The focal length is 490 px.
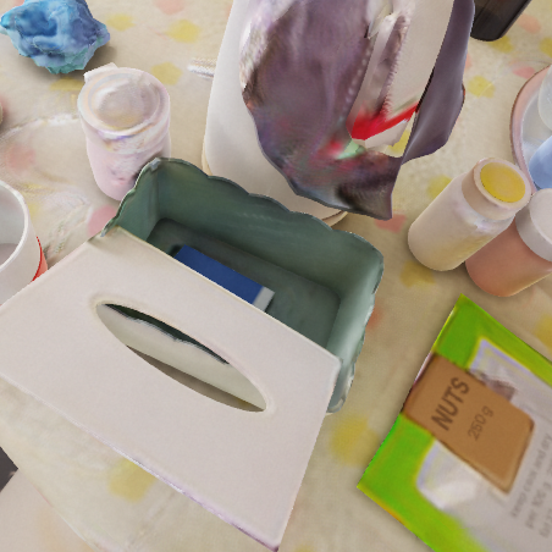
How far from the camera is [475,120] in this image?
1.641 feet

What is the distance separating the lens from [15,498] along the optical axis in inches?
38.91

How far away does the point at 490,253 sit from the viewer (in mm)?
398

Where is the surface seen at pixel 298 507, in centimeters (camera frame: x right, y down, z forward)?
(1.3, 14.0, 34.7)

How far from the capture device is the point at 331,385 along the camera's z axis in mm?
287

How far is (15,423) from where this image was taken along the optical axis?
1.084ft

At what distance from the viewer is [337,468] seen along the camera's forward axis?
0.36m

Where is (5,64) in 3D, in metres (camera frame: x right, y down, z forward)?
(-0.252, -0.199, 0.420)

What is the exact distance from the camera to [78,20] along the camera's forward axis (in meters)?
0.40

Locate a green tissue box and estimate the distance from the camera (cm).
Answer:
[28, 332], 23.5 cm

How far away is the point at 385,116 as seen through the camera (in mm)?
263

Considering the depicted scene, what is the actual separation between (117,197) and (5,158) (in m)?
0.10

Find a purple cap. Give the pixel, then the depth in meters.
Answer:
[282,56], 0.249 meters

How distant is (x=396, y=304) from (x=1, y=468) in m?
0.91

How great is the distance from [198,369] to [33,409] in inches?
4.36

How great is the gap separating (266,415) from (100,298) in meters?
0.10

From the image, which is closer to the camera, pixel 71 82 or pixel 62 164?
pixel 62 164
